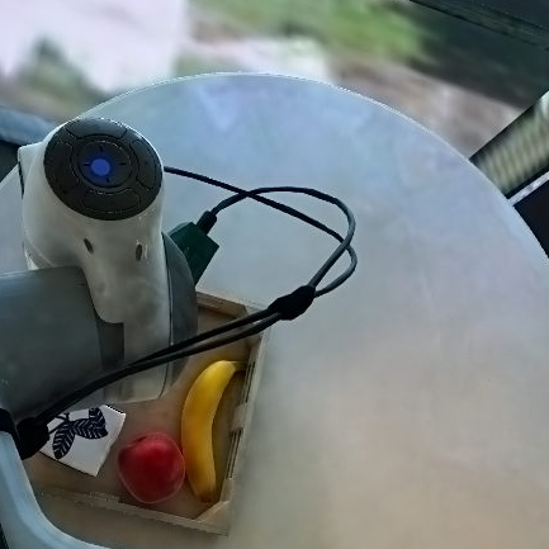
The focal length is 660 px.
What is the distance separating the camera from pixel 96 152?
38.4 centimetres

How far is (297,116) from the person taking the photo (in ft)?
3.303

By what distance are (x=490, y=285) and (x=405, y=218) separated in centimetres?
15.9

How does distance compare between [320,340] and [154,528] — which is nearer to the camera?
[154,528]

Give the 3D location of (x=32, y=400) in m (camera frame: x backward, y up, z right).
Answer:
(-0.380, -0.075, -0.145)

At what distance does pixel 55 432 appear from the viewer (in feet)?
2.230

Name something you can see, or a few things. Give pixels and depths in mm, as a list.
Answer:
- yellow banana [197,468]: 753 mm
- red apple [152,479]: 702 mm

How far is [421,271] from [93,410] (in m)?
0.519

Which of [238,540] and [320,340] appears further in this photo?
[320,340]

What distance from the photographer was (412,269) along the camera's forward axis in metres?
0.980

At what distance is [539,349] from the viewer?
100.1 centimetres

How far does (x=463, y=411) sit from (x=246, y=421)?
0.330 meters

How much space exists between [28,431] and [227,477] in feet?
1.481

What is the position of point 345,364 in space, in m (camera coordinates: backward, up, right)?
(-0.900, -0.122, 0.095)

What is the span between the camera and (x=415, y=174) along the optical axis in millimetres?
1036

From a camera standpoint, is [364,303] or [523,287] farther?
[523,287]

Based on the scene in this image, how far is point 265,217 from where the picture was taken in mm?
936

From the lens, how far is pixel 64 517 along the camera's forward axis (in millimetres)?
727
